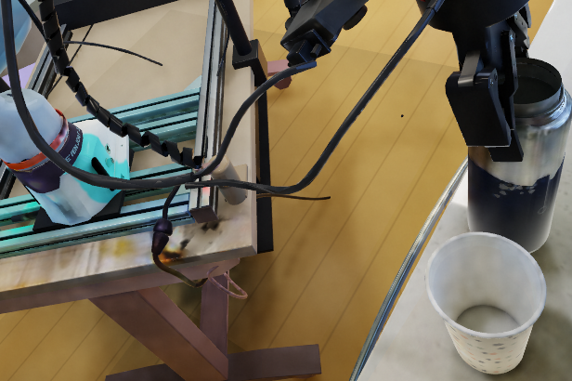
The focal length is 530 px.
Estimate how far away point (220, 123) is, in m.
1.029
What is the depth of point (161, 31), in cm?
134.6
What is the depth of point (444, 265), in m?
0.444
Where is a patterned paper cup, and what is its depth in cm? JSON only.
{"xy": [474, 273], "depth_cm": 46.4}
